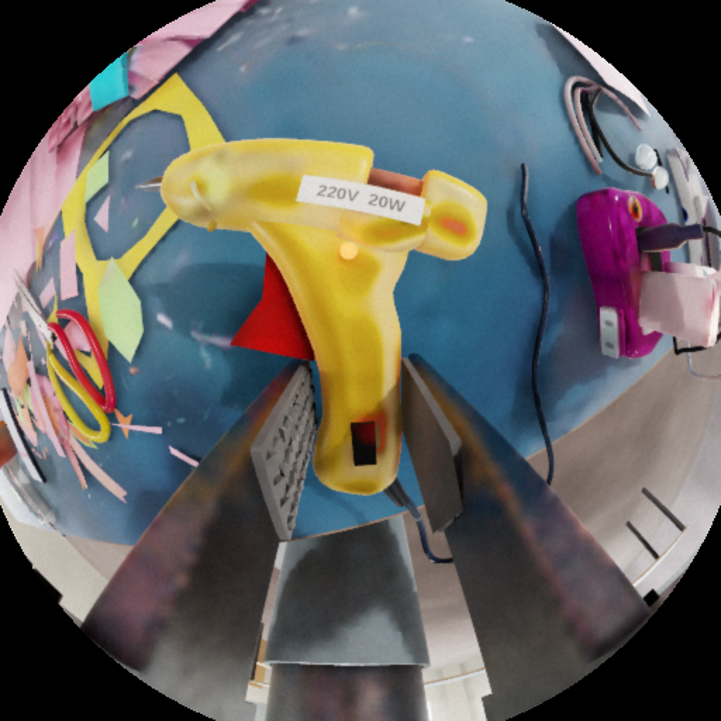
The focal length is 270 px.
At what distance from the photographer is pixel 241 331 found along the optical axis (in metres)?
0.074

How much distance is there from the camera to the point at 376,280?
0.066m

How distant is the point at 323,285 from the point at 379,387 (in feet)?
0.103

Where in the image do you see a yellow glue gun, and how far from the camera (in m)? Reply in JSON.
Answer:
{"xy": [314, 206], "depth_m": 0.059}

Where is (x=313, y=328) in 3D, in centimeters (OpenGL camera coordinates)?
(-1.2, 0.8, -6.9)

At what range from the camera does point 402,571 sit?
0.771 ft

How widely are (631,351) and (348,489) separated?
0.172 meters

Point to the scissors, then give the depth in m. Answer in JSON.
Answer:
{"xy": [86, 390], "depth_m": 0.120}

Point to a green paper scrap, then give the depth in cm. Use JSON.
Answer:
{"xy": [114, 289], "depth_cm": 10.9}

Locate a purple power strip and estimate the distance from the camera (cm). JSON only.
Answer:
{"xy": [618, 220], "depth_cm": 7.7}

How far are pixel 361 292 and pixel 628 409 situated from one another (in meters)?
1.937

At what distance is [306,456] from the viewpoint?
6.9cm

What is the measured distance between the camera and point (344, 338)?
0.227 ft

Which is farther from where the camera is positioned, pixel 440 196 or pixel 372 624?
pixel 372 624

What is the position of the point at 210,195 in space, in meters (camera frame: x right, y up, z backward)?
(-0.041, 0.046, -0.056)

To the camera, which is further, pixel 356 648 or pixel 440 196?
pixel 356 648

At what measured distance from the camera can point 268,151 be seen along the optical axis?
53mm

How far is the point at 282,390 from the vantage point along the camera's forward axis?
0.061 metres

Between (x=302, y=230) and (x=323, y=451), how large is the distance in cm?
6.4

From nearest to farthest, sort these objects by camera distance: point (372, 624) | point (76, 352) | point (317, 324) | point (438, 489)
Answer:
1. point (438, 489)
2. point (317, 324)
3. point (76, 352)
4. point (372, 624)

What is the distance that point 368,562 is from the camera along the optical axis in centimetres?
22.8

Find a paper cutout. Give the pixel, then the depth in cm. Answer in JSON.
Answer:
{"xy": [95, 269], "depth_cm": 10.4}

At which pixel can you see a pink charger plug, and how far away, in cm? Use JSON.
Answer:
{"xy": [655, 292], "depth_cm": 7.5}
